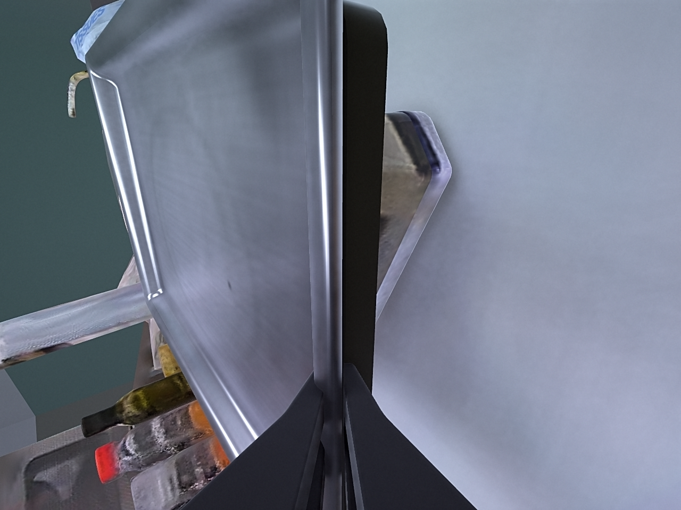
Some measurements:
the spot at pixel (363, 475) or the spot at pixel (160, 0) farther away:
spot at pixel (160, 0)
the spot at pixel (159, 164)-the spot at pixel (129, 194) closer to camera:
spot at pixel (159, 164)
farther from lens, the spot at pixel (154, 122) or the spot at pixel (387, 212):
spot at pixel (154, 122)
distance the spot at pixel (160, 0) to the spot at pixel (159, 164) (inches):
5.9
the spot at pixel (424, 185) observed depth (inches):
6.2
